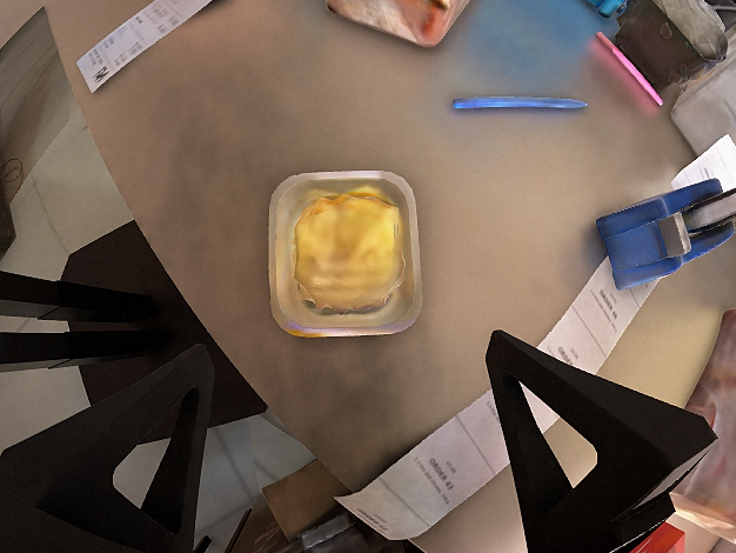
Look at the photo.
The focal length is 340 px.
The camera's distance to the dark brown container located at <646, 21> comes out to twenty-one centimetres.
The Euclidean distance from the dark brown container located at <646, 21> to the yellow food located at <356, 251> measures forty-two centimetres.
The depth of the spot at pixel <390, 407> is twenty centimetres.
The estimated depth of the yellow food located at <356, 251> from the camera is eighteen centimetres.
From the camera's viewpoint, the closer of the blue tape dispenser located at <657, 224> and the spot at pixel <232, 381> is the blue tape dispenser located at <657, 224>.
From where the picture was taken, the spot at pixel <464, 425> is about twenty centimetres away.
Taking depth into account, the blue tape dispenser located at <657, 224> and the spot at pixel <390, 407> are twenty-two centimetres apart.
